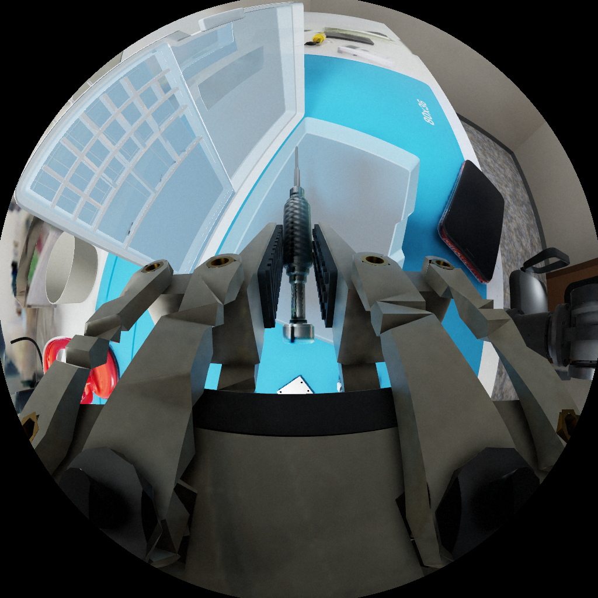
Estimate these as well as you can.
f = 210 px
What's farther from the viewpoint: the black chair @ 528,298 or the translucent organizer box @ 226,96? The black chair lies farther out.
Am I right that the metallic screwdriver @ 295,238 is closer to the camera than the short hollow cylinder @ 77,278, or not? yes
Estimate depth: the point at 359,254. About 4.4 cm.
What's the z-distance of the point at 337,247 from the camera? Estimated at 6.4 cm.
Range to the point at 116,376? Approximately 12.5 cm.
how far is the short hollow cylinder @ 77,278 from the metallic screwdriver @ 295,238 in real life About 20.7 cm.
Depth ordering question: the point at 220,433 in front of the point at 473,246 relative to the camera? yes
